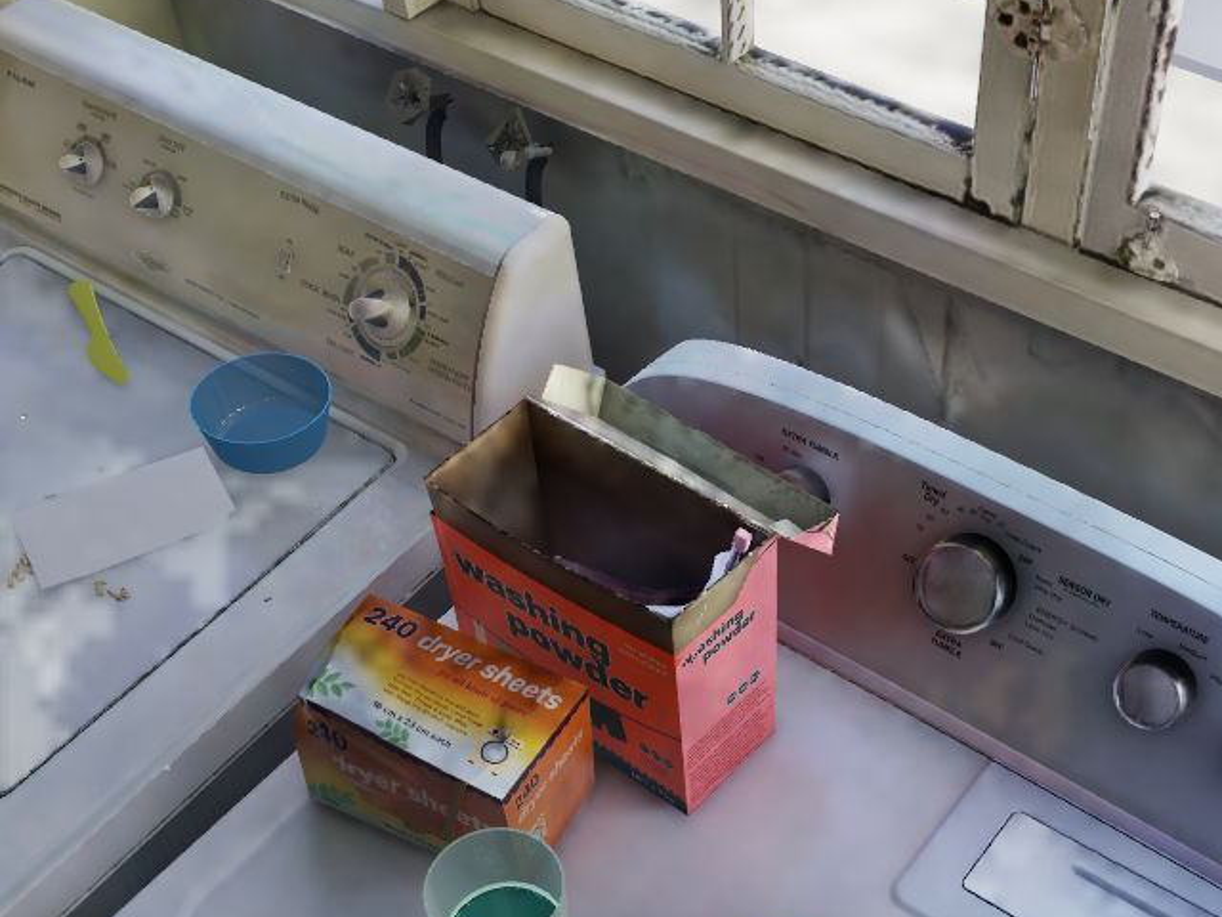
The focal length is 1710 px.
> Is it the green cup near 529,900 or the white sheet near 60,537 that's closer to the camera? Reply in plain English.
Pretty sure it's the green cup.
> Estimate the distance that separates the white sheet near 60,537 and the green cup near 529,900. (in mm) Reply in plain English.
Best guess: 577mm.
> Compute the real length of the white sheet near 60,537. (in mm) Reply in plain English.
My estimate is 166mm.
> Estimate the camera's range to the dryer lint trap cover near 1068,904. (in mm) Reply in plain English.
Somewhere near 1180mm.
